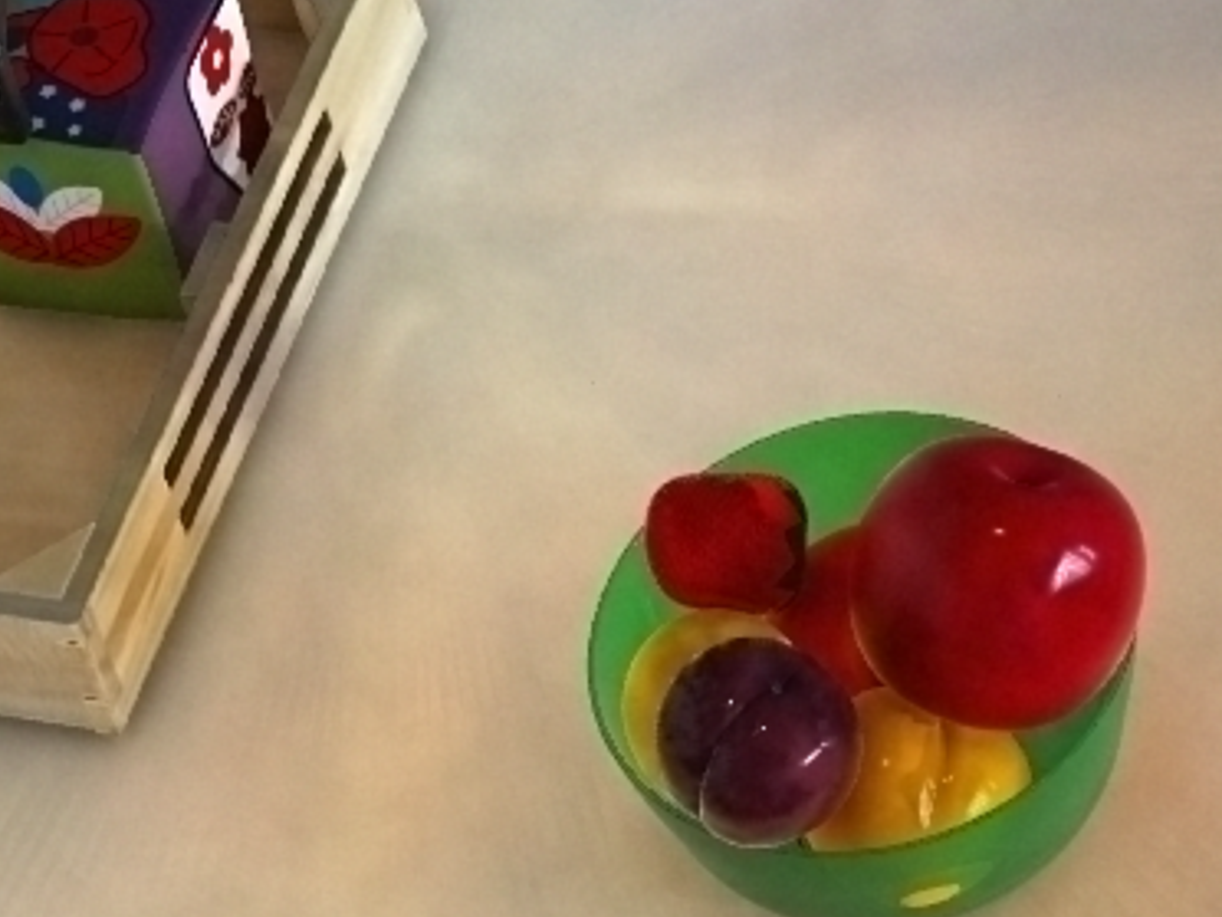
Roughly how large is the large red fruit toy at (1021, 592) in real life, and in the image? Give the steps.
Real size ≈ 7.9 cm
Opposite edges: (854, 537), (1134, 630)
Size in pixels = sqrt((1134 - 854)^2 + (630 - 537)^2) = 295 px
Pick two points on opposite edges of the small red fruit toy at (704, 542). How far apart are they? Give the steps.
Real size ≈ 4.5 cm
Opposite edges: (643, 542), (807, 542)
Size in pixels = 807 - 643 = 164 px
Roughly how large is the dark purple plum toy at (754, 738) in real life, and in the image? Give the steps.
Real size ≈ 5.6 cm
Opposite edges: (683, 667), (830, 814)
Size in pixels = sqrt((830 - 683)^2 + (814 - 667)^2) = 208 px
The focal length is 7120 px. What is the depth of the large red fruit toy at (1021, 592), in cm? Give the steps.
Distance from the camera = focal length * real size / size in pixels = 7120 * 7.9 / 295 = 190.7 cm
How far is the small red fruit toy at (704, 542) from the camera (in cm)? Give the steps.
Distance from the camera = focal length * real size / size in pixels = 7120 * 4.5 / 164 = 195.4 cm
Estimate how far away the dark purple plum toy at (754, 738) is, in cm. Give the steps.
Distance from the camera = focal length * real size / size in pixels = 7120 * 5.6 / 208 = 191.7 cm
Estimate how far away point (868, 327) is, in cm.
214.0
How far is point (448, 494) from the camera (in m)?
2.14
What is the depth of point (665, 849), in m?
2.04
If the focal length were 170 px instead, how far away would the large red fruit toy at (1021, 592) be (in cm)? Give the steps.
Distance from the camera = focal length * real size / size in pixels = 170 * 7.9 / 295 = 4.6 cm
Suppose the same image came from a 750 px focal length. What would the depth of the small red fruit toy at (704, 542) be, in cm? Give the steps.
Distance from the camera = focal length * real size / size in pixels = 750 * 4.5 / 164 = 20.6 cm
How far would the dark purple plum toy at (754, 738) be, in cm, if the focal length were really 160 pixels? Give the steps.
Distance from the camera = focal length * real size / size in pixels = 160 * 5.6 / 208 = 4.3 cm
